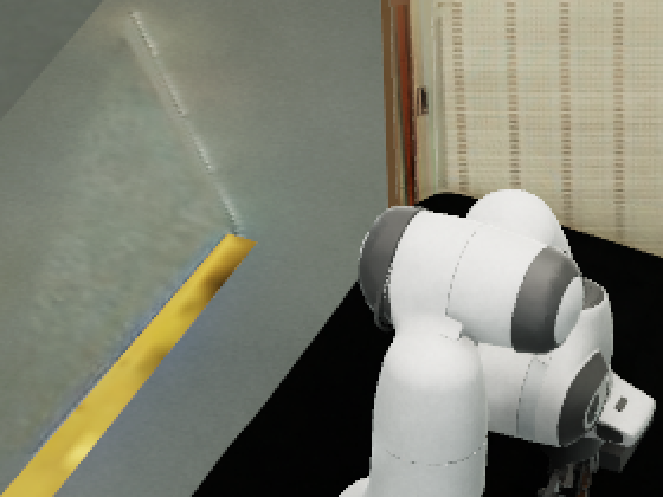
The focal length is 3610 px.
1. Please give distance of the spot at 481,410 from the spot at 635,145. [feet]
About 3.8 feet.
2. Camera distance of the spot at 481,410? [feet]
About 11.2 feet.
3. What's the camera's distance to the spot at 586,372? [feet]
About 12.4 feet.
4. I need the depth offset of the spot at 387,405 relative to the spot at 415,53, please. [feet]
About -3.3 feet.
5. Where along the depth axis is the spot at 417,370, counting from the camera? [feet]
About 11.1 feet.
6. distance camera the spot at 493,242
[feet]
About 11.1 feet.
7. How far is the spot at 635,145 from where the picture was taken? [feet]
About 14.8 feet.
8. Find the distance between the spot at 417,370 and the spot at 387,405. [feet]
About 0.2 feet.
